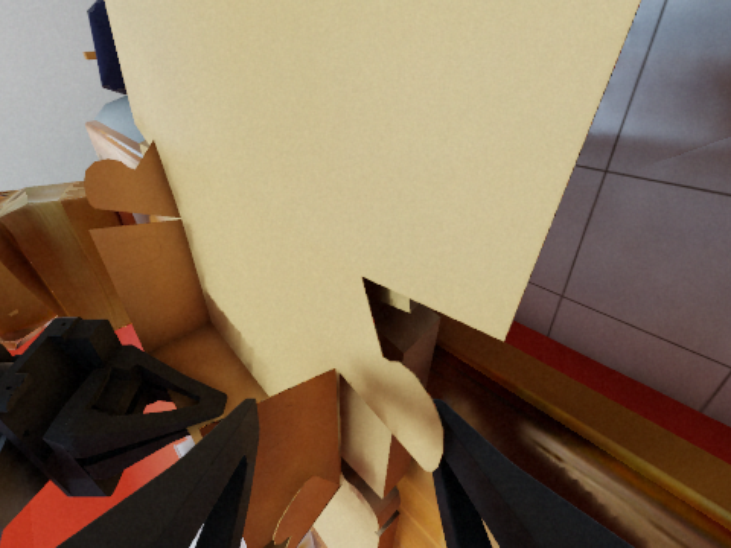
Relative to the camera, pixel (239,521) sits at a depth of 8.8 cm.
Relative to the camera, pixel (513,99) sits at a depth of 5.7 cm.
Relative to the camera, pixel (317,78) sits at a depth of 8.7 cm.
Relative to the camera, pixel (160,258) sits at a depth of 23.0 cm.
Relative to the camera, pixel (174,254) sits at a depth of 23.5 cm.
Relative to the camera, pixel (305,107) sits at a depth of 9.3 cm.
